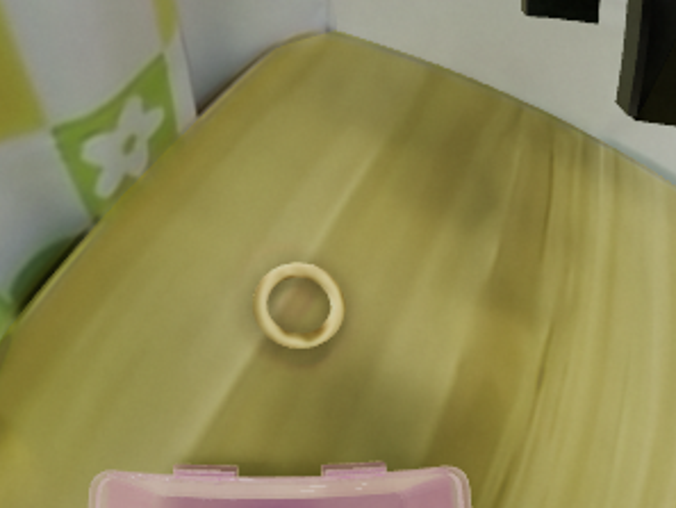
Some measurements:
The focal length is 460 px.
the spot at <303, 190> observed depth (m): 0.232
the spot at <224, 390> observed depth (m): 0.170
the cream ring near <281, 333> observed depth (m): 0.179
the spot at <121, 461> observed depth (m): 0.147
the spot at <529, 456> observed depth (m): 0.169
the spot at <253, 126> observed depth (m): 0.255
